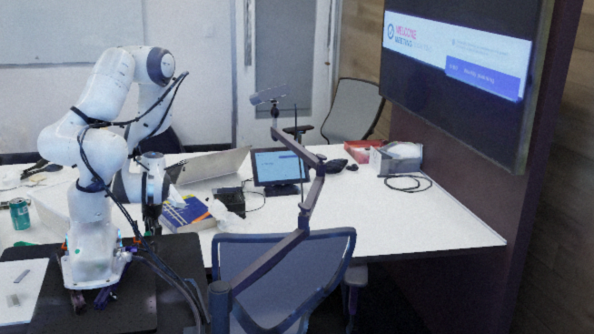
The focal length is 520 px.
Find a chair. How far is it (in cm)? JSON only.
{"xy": [288, 323], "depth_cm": 162.5}
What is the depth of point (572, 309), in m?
2.100
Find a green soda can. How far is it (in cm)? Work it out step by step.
Pixel: (17, 209)
Endpoints: (16, 197), (22, 231)
Span in the image = sqrt((22 - 16)**2 + (231 - 197)**2) = 35 px
True span ~ 13.2 cm
Distance from the camera = focal length * true span / span in the image = 520 * 13.2 / 35 = 196.1 cm
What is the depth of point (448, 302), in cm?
245.9
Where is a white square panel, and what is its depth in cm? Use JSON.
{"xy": [11, 297], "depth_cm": 138.1}
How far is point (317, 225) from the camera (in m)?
2.112
